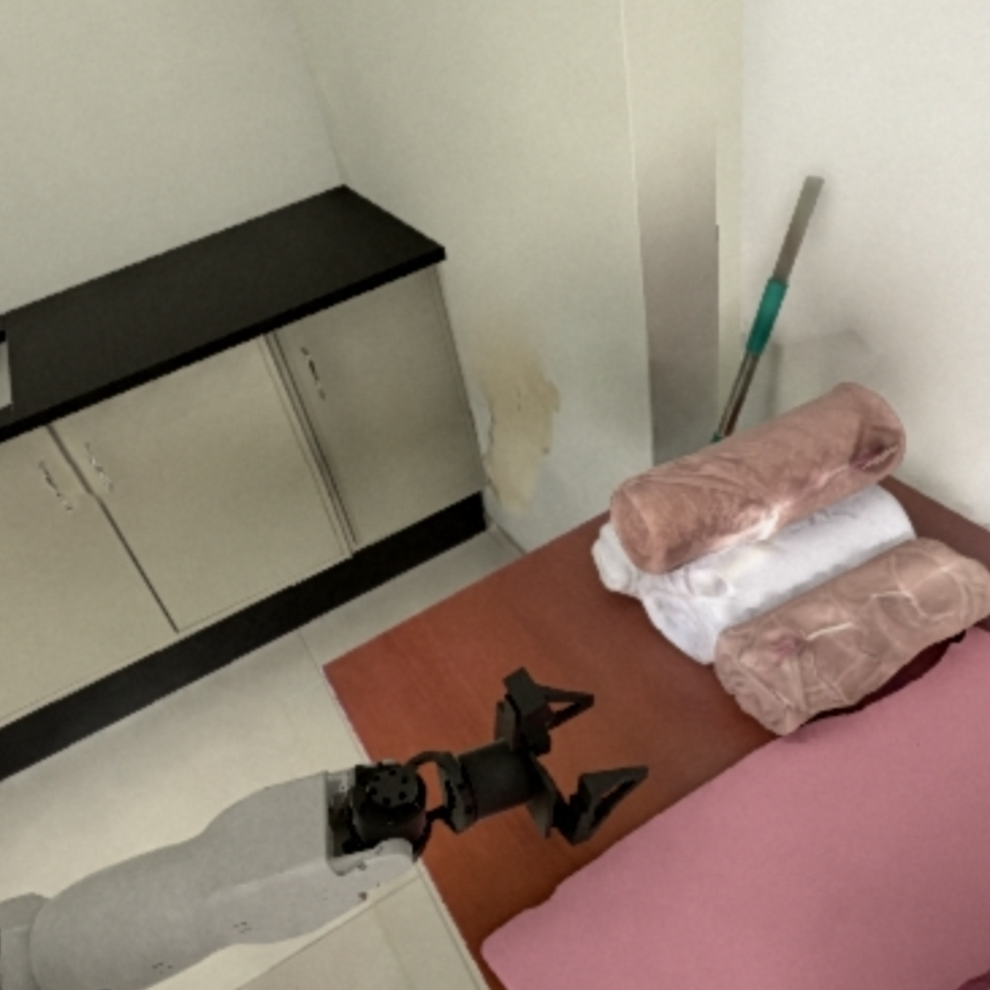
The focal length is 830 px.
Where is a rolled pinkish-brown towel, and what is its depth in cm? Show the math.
Pixel: (858, 429)
Endpoints: (620, 542), (900, 418)
Span in pixels = √((900 - 620)² + (542 - 418)²) = 306 px
Physical span ≈ 34.0 cm
Distance = focal length · physical span / span in pixels = 830 · 34.0 / 306 = 92.2 cm
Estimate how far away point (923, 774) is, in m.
0.80
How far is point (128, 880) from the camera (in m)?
0.69
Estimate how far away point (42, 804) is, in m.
2.00
